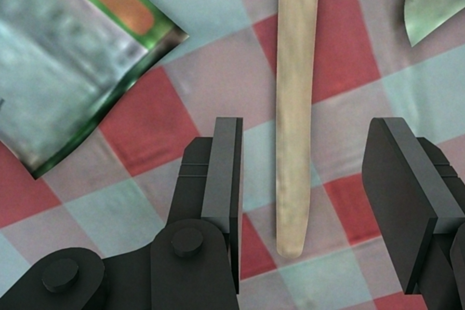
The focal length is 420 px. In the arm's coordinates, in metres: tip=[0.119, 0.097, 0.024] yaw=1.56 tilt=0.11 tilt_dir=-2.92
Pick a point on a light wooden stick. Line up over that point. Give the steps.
Light wooden stick: at (298, 101)
Spot straight below the gripper: (291, 79)
Offset right in the picture ≈ 0.004 m
Offset up in the picture ≈ -0.009 m
Picture right, in the arm's axes = (cos(yaw), sin(yaw)) = (cos(1.56), sin(1.56)) = (0.011, 1.000)
Picture up, in the arm's axes = (-sin(yaw), cos(yaw)) = (-1.000, 0.011)
Move = offset right × picture right + offset up × picture up = 0.004 × (0.011, 1.000) + (-0.009) × (-1.000, 0.011) = (0.009, 0.004) m
New position = tip + move = (0.119, 0.097) + (0.009, 0.004) = (0.128, 0.101) m
Distance to move = √(0.009² + 0.004²) = 0.010 m
Lined up before the move (within 0.02 m)? 0.010 < 0.02, so yes
